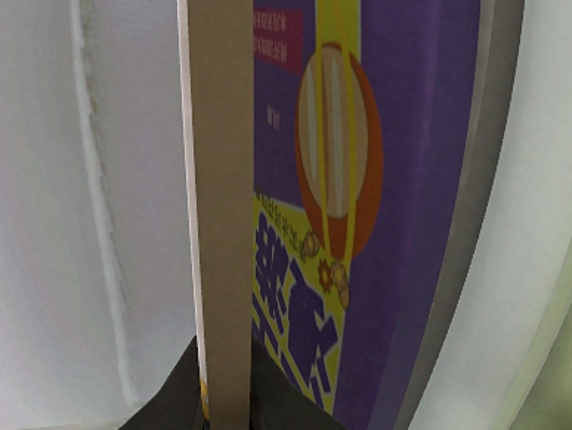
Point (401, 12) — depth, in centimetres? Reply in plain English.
In this image, the depth of point (401, 12) is roughly 6.8 centimetres.

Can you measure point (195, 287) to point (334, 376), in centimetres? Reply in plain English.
A string stretched from point (195, 287) to point (334, 376) would measure 6.4 centimetres.

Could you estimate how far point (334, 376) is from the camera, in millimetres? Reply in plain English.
Point (334, 376) has a depth from the camera of 112 millimetres.

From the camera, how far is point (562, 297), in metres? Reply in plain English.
Measured from the camera, point (562, 297) is 0.069 metres away.

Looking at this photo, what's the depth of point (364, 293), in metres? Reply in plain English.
From the lens, point (364, 293) is about 0.094 metres away.

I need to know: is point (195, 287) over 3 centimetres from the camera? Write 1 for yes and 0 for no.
1

